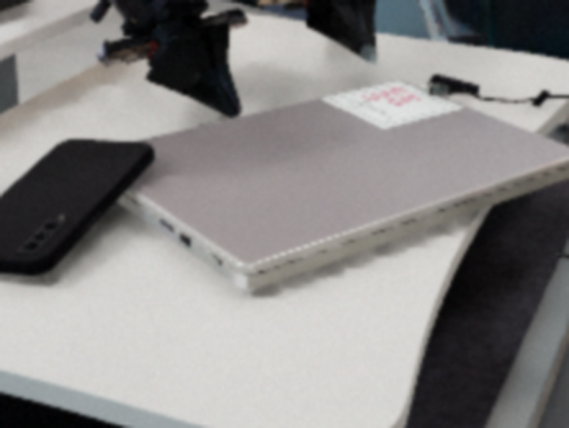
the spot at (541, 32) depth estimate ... 1.97 metres
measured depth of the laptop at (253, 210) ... 0.76 metres
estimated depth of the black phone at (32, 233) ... 0.73 metres
